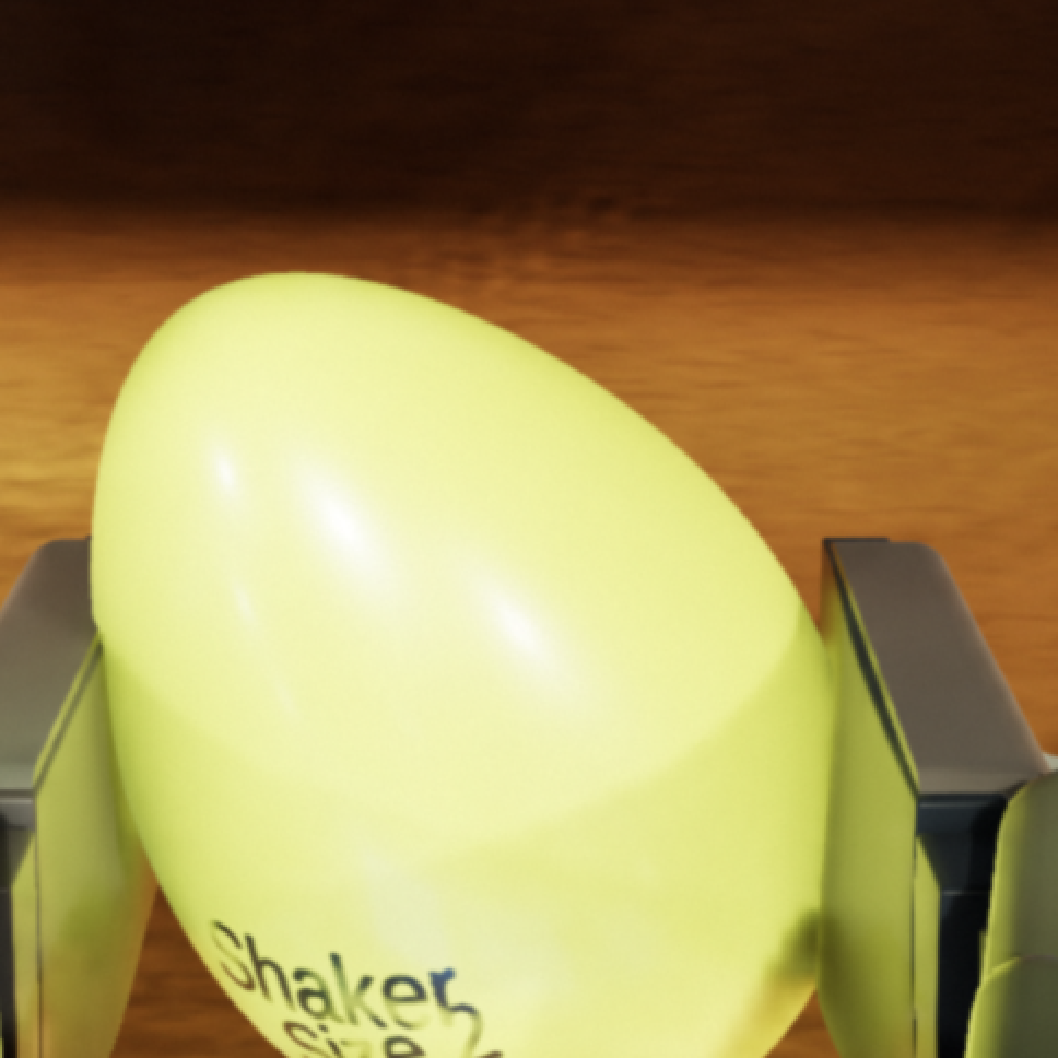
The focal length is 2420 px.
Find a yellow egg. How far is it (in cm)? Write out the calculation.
Position in the image: (355, 569)
Endpoints: (112, 713), (832, 713)
Size in the image = 832 - 112 = 720 px
Real size ≈ 3.6 cm
Distance = focal length * real size / size in the image = 2420 * 3.6 / 720 = 12.1 cm
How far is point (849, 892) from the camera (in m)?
0.12
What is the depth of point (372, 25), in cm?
21.4
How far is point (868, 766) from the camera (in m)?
0.11
